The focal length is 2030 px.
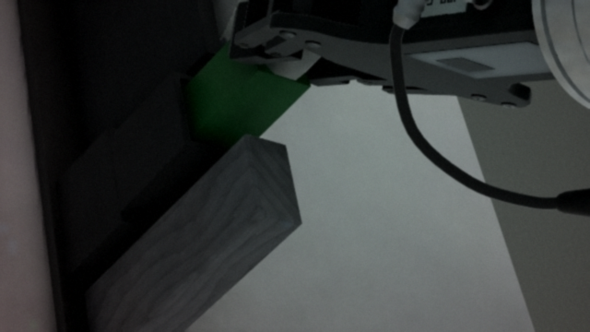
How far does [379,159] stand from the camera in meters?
0.815

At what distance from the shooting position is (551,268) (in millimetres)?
2175

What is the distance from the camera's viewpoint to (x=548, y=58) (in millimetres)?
487

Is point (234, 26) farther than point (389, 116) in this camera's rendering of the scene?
No

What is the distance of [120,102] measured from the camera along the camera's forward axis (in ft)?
2.258

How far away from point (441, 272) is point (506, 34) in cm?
30.3

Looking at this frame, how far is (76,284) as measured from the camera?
0.667 meters

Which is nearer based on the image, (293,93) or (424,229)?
(293,93)

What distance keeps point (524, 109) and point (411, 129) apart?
1820 millimetres

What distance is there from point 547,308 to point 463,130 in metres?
1.293

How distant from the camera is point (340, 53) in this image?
0.560m

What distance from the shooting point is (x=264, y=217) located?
595mm

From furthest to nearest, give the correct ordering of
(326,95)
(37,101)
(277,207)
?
(326,95) → (37,101) → (277,207)

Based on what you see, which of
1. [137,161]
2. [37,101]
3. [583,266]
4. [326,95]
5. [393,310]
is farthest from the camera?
[583,266]

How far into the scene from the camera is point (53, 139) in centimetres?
69.9

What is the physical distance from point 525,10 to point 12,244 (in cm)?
23.6

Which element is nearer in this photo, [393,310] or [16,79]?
[16,79]

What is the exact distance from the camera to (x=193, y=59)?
0.656 metres

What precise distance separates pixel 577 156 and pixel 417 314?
158.2 cm

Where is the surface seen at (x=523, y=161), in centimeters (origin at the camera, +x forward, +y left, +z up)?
(225.7, -25.3, 0.5)

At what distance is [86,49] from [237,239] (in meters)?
0.142

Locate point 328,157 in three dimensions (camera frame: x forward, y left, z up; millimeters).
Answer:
(796, -13, 3)

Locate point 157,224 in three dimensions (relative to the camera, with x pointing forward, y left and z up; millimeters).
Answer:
(639, 43, -18)
